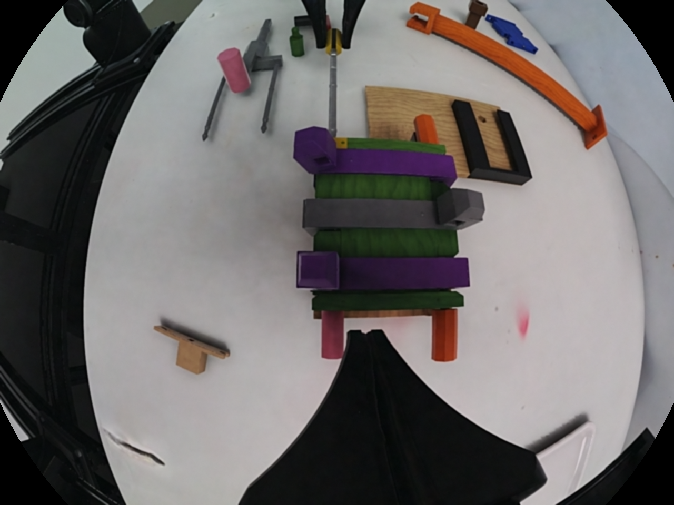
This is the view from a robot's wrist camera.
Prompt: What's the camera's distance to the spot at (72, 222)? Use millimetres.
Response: 218 mm.

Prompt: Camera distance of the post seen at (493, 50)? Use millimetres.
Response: 202 mm.

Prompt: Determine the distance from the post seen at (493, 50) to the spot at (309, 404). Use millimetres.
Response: 420 mm.

